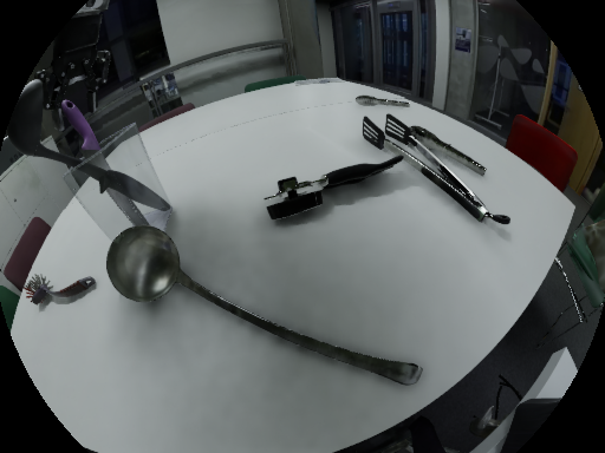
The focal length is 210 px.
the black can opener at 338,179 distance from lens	11 inches
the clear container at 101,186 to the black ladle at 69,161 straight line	2 inches
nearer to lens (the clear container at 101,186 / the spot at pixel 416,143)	the clear container at 101,186
